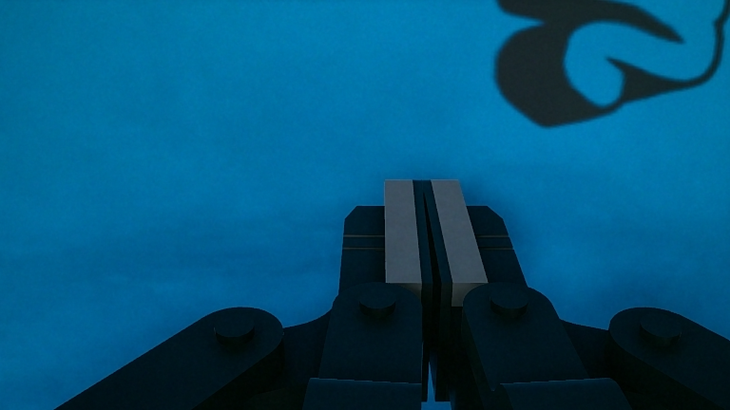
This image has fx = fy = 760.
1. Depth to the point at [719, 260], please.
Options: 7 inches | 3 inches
7 inches
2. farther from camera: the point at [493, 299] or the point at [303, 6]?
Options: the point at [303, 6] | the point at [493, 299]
the point at [303, 6]
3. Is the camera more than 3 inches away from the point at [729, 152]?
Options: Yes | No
Yes
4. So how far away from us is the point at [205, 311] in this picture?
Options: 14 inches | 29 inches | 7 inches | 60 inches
7 inches
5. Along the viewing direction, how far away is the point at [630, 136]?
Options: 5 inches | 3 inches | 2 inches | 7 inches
7 inches
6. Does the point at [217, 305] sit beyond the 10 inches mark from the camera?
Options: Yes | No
No
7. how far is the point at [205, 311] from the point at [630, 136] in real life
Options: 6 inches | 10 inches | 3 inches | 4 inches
4 inches
